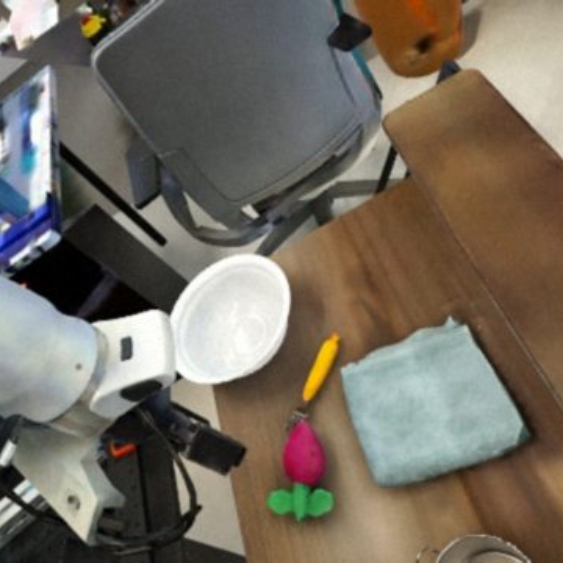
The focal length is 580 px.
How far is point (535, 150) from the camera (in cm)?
65.7
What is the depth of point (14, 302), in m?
0.402
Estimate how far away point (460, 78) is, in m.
0.770
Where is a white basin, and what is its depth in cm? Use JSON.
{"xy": [238, 338], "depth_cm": 89.9}
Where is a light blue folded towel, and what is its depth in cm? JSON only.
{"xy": [448, 427], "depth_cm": 65.6}
